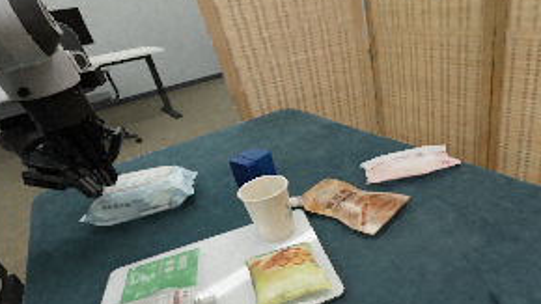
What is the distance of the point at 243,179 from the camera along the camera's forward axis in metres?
0.732

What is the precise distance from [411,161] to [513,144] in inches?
15.96

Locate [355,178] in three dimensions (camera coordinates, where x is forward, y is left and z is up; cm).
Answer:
(67.4, -17.5, -5.5)

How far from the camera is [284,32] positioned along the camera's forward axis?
1165mm

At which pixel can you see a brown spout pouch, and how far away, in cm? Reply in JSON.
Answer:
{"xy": [351, 204], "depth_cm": 55.6}

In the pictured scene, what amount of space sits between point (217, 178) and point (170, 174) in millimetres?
101

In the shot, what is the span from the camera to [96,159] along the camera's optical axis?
0.673 meters

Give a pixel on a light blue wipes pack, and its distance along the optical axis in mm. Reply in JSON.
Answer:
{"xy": [144, 194], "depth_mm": 725}

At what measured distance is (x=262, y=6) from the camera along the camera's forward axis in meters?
1.132

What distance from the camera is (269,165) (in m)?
0.727

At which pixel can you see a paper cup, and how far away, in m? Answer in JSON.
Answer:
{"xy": [277, 226], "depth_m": 0.530}

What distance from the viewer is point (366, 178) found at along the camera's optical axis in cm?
66.3

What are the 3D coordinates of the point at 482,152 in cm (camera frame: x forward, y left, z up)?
(90.3, -61.4, 0.0)

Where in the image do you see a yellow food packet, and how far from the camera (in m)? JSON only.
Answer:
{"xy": [299, 265], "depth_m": 0.441}

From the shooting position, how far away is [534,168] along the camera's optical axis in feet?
2.531

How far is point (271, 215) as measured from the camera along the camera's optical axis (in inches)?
20.49
